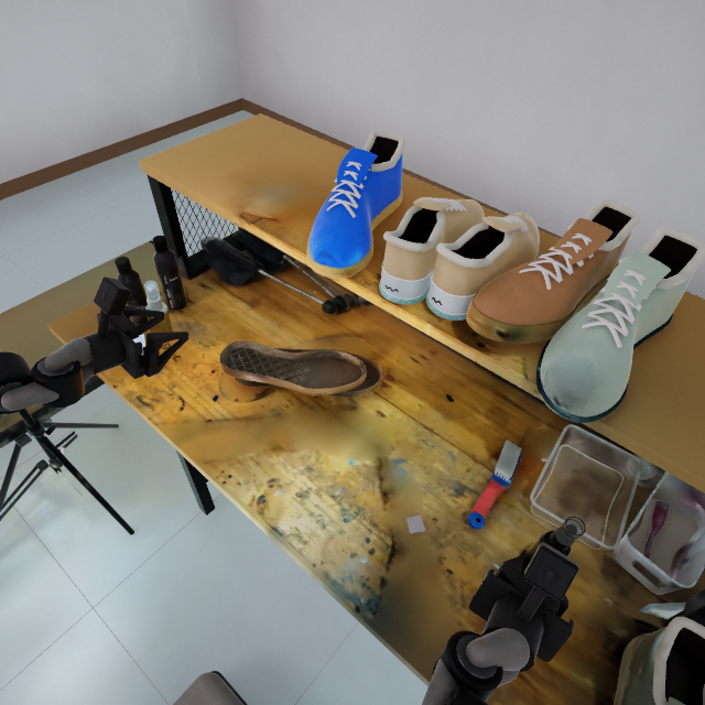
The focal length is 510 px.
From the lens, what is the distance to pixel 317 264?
2.253ft

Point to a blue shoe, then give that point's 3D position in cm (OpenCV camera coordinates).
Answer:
[353, 199], at (0.1, -21.3, 70.5)

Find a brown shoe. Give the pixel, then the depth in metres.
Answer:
(543, 296), 0.586 metres

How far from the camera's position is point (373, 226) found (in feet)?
2.572

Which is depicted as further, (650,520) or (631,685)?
(650,520)

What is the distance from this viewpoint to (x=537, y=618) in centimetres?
55.8

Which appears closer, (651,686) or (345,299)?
(651,686)

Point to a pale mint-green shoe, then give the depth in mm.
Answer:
(604, 344), 538 mm

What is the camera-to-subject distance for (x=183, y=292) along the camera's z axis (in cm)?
101.4

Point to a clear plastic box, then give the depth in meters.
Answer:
(570, 484), 0.795 meters

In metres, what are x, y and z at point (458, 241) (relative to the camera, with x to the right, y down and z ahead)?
(0.134, -0.140, 0.639)

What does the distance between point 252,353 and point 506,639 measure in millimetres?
605

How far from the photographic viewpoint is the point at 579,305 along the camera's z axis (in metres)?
0.626

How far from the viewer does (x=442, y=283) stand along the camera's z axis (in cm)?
62.5

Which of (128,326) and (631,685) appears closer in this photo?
(631,685)

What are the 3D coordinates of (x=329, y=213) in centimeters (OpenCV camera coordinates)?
(-3.2, -19.5, 70.9)

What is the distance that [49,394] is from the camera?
65.4cm

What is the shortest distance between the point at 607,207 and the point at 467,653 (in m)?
0.564

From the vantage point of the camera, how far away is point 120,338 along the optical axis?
74.1 cm

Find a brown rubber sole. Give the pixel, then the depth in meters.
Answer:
(308, 370), 0.896 meters

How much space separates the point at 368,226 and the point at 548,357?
0.309m

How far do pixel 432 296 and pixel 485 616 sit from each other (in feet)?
1.289
